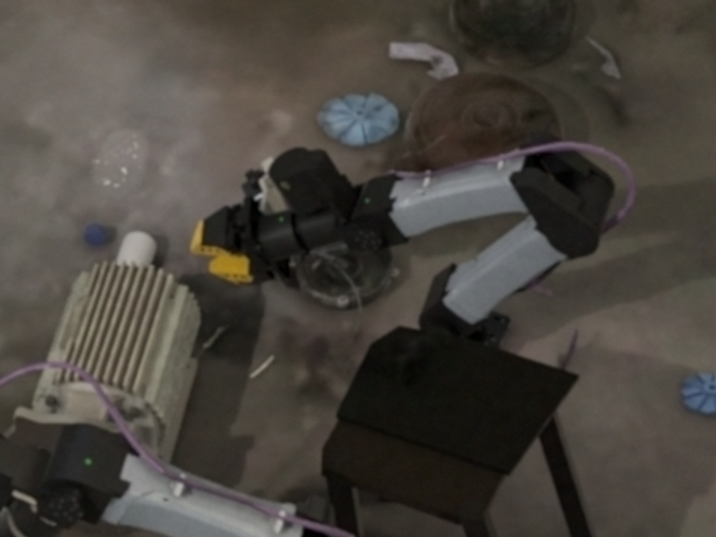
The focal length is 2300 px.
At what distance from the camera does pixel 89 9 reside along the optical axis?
3.349 meters

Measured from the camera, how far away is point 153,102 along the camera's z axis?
3223mm

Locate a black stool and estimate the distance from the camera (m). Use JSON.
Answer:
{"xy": [409, 402], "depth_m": 2.481}

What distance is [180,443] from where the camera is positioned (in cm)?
282.6

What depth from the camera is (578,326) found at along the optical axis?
296.3cm

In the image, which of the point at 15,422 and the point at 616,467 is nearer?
the point at 15,422

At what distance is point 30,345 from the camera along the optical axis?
2925 mm

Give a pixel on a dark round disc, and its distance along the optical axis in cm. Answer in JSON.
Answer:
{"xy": [521, 2], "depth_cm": 330.6}

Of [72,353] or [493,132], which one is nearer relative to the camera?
[72,353]

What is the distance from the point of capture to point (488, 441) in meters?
2.447

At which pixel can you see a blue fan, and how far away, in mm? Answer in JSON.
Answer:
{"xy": [362, 128], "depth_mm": 3194}

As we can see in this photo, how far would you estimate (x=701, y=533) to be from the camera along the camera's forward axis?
2.748 meters

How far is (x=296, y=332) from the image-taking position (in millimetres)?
2948

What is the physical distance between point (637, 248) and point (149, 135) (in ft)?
2.260

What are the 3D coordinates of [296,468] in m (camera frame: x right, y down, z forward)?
(-0.074, 0.243, 2.803)

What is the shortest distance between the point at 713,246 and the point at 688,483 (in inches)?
15.77

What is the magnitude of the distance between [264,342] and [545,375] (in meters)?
0.535

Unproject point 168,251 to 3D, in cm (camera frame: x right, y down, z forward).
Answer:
(-24.8, -2.3, 303.7)

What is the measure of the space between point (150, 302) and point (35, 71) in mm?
636
